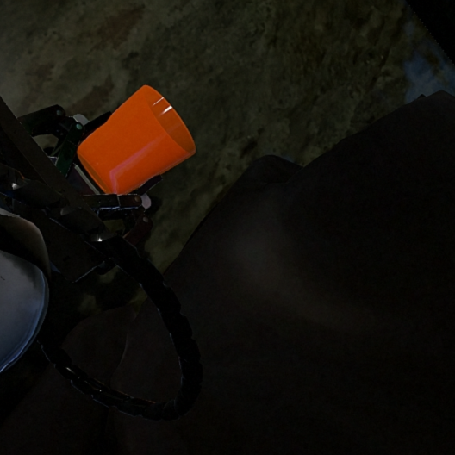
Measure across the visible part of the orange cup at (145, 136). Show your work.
Real span ≈ 9.6 cm
Endpoints: (92, 177), (177, 113)
Span in pixels = √((177 - 92)² + (177 - 113)²) = 106 px
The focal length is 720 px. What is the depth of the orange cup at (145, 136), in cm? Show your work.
Distance from the camera = focal length × real span / span in pixels = 720 × 9.6 / 106 = 65.2 cm
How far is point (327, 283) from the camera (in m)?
0.609
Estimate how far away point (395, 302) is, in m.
0.555
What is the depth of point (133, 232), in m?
0.590
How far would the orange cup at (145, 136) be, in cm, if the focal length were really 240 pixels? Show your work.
Distance from the camera = focal length × real span / span in pixels = 240 × 9.6 / 106 = 21.7 cm
